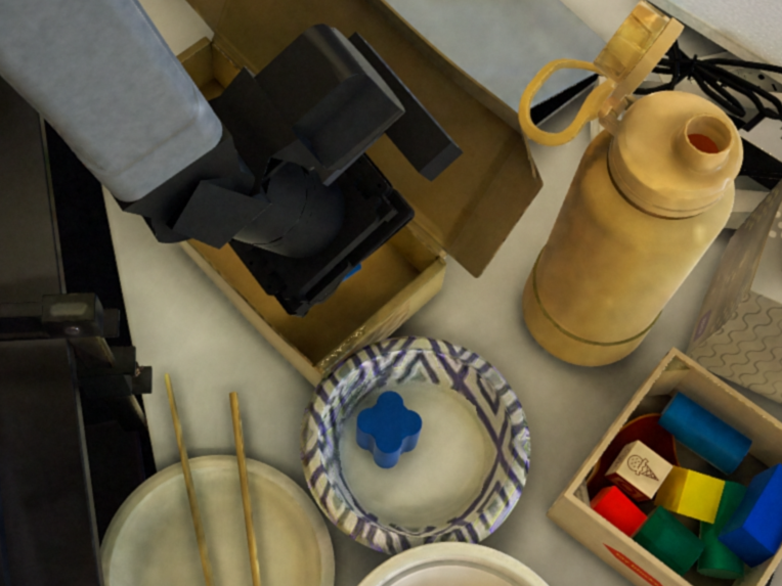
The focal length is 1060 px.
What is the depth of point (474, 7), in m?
0.84
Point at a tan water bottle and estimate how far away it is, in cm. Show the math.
Pixel: (587, 261)
Endpoints: (552, 228), (680, 285)
Apparent size = sqrt((680 - 552)^2 + (285 - 228)^2) = 140 px
True size ≈ 8.6 cm
Distance from the camera = focal length * true size / apparent size = 1060 * 8.6 / 140 = 65.1 cm
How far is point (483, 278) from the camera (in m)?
0.79
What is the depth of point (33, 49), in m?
0.36
